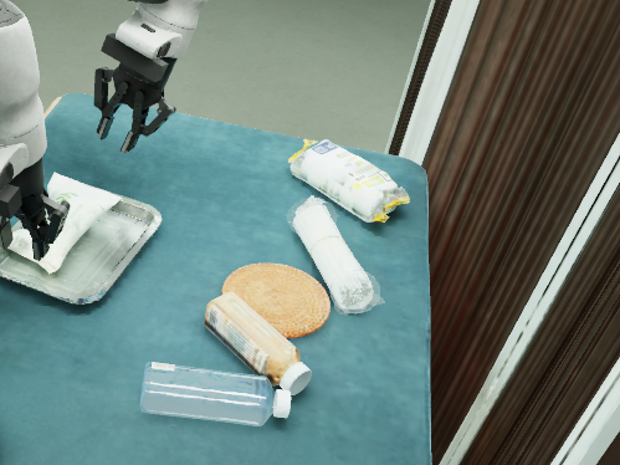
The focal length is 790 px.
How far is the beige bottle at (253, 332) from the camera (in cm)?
99.2
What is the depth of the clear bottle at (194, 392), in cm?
91.7
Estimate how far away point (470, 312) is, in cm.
132.3
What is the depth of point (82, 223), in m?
1.143
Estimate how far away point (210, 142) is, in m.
1.434
